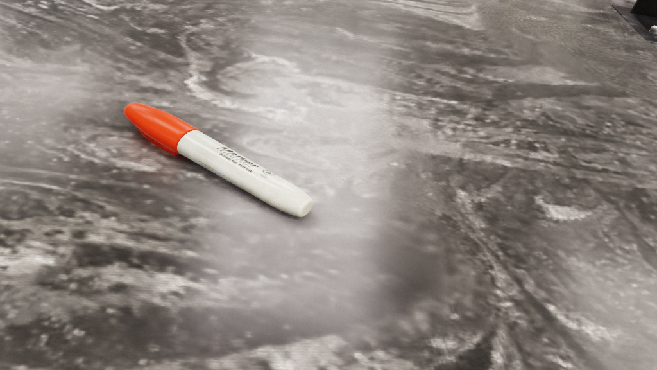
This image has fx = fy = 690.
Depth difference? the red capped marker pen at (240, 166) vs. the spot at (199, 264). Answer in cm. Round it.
5cm

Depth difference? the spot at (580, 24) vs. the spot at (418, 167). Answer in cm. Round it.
34cm

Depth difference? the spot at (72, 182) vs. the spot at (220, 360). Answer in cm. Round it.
9cm

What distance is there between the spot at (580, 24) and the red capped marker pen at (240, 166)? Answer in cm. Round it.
54cm

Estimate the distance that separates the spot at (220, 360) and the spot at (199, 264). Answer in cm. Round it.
6cm

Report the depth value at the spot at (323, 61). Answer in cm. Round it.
57cm

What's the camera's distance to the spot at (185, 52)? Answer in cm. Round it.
54cm

